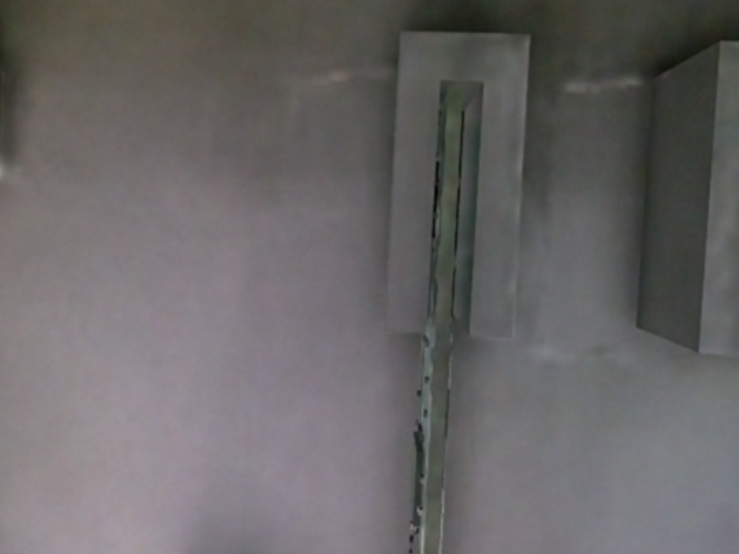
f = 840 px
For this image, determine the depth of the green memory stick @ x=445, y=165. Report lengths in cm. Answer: 9.2 centimeters
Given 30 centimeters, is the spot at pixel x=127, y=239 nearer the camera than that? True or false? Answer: true
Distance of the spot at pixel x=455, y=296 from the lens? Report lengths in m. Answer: 0.121 meters
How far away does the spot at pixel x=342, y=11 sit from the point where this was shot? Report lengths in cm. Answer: 12.2 centimeters
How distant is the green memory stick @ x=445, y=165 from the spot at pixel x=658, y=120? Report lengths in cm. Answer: 4.1 centimeters
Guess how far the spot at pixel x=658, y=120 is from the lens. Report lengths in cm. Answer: 11.7 centimeters
